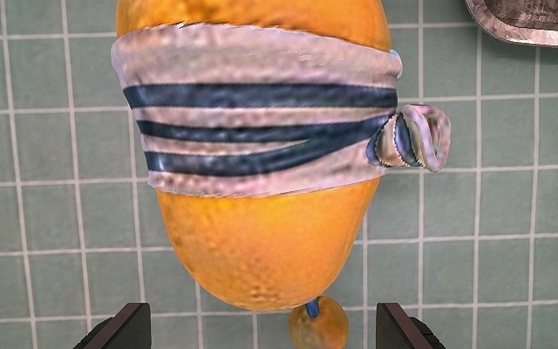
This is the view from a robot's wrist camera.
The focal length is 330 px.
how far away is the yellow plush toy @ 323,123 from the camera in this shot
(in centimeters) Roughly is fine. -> roughly 12 centimetres
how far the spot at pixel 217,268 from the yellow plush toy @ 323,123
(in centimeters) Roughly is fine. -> roughly 7 centimetres
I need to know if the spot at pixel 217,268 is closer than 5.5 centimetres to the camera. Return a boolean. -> false
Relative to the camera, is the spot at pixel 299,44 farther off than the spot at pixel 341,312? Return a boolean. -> false
